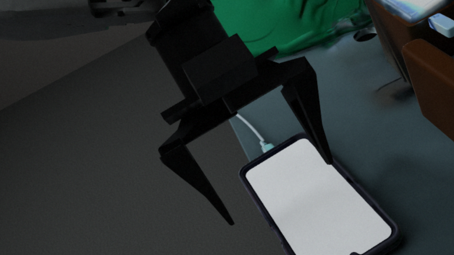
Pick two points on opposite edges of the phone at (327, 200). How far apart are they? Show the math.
Real size: about 7.8 cm
Opposite edges: (275, 234), (358, 182)
Size in pixels = sqrt((358 - 275)^2 + (234 - 182)^2) = 98 px
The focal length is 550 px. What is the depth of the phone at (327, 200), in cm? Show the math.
Depth = focal length * real size / size in pixels = 550 * 7.8 / 98 = 43.8 cm
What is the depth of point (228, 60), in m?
0.349
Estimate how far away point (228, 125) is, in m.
1.980
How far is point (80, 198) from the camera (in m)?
2.018
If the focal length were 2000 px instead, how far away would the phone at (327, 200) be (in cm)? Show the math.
Depth = focal length * real size / size in pixels = 2000 * 7.8 / 98 = 159.2 cm
